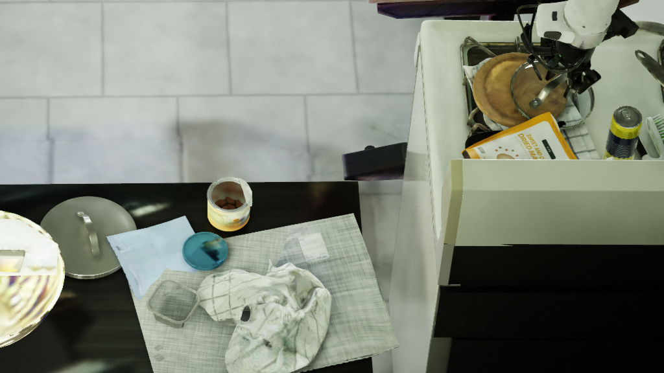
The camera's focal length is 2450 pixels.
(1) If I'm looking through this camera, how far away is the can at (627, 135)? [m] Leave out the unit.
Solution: 4.51
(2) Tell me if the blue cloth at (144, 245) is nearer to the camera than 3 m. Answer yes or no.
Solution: No.
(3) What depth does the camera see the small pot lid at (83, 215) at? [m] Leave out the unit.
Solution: 4.62
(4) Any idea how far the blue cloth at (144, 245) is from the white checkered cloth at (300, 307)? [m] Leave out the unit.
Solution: 0.33
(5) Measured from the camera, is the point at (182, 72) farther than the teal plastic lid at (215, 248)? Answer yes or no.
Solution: Yes.
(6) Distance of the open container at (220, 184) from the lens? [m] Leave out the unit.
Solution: 4.70
